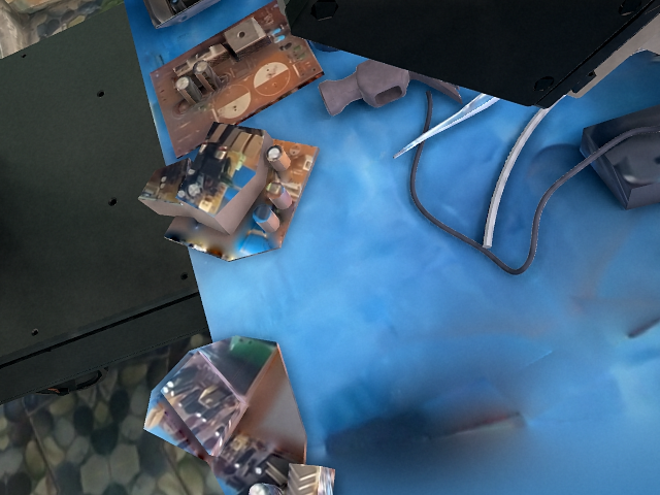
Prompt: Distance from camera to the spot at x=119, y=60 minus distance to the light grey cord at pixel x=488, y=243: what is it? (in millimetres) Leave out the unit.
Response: 529

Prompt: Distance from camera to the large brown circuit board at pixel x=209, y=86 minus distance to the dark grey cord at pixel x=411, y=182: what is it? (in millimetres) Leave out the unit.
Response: 83

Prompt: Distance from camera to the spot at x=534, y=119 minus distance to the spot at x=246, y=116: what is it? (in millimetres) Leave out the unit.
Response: -81

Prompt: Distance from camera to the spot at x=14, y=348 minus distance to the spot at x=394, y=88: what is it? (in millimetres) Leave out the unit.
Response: 315

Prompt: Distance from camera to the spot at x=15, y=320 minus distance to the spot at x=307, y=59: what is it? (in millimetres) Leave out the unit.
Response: 291

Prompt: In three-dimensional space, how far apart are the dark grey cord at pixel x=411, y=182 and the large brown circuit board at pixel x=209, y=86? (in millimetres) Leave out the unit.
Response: 200

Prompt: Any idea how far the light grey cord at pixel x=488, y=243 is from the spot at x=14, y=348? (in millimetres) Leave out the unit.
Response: 639

